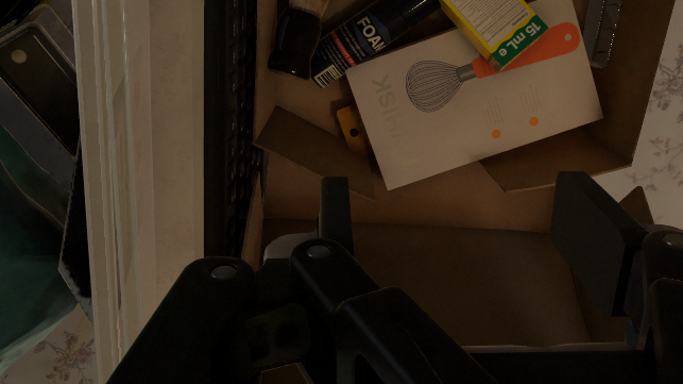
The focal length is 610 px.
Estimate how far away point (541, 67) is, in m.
0.498
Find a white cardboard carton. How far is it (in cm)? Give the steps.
Pixel: (403, 114)
Opposite edges: (445, 30), (488, 157)
Apparent span = √((488 − 445)² + (157 − 30)²) = 134 px
True span ≈ 11.2 cm
Distance = focal length × true span / apparent span = 610 × 11.2 / 134 = 51.0 cm
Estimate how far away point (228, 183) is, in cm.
44.6
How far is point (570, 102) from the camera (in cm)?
50.4
